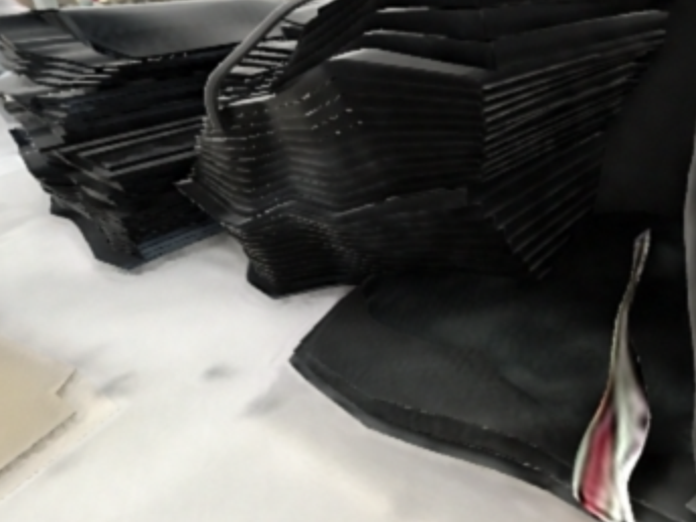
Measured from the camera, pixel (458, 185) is 189 millimeters away.
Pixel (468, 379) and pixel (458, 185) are 102 millimeters apart.
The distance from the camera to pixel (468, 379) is 236 millimeters.
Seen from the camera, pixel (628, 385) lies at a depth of 165 millimeters.
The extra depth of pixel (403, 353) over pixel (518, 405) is 42 millimeters.
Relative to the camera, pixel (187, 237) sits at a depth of 410 millimeters.
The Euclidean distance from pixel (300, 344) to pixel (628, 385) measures 182 millimeters.
